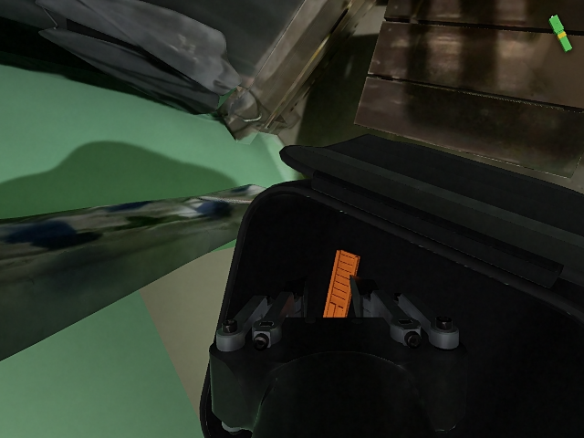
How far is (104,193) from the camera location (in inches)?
21.44

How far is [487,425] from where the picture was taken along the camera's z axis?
0.199 metres

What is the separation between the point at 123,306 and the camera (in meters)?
1.648

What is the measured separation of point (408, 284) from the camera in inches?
9.13

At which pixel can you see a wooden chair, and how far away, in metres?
(474, 35), 0.462 metres

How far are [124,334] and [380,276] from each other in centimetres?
165.8

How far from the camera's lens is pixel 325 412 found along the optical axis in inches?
2.59

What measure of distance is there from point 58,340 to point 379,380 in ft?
5.633

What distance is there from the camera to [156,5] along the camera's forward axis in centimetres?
55.0

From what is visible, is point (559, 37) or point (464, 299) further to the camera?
point (559, 37)

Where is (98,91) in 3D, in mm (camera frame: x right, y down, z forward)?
(-392, -259, 679)

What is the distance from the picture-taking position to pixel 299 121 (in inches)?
41.67

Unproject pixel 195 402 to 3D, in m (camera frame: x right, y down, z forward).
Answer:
(-0.451, 0.871, 1.550)

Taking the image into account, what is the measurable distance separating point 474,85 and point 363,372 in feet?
1.730

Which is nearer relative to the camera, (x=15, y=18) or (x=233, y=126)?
(x=15, y=18)

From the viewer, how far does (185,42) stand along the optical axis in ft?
1.980

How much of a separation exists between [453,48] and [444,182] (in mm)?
421

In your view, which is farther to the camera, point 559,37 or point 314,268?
point 559,37
